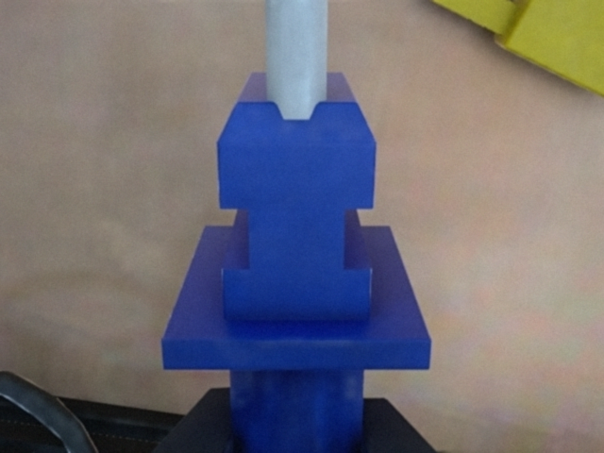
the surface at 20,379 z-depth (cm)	16
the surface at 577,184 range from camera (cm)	17
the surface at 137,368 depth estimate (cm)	19
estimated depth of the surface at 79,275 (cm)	18
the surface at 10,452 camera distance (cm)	18
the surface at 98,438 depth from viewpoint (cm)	18
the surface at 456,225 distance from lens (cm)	17
